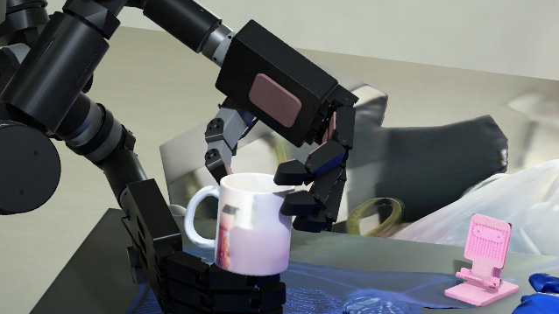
quick check: the olive-yellow looped band seen at column 378, row 201 or the pink phone stand seen at column 484, row 291 closer to cam?
A: the pink phone stand
B: the olive-yellow looped band
=> A
Depth of pixel column 309, row 210 from the viewer?
A: 2.10 m
B: 4.22 m
=> A
Pick the farther one: pixel column 77, row 261 or pixel column 161, row 227.
A: pixel column 77, row 261
B: pixel column 161, row 227
=> A
Which one is closer up, the white coffee mug seen at column 255, row 235 or pixel column 124, row 141?
A: pixel column 124, row 141
B: the white coffee mug seen at column 255, row 235
=> B
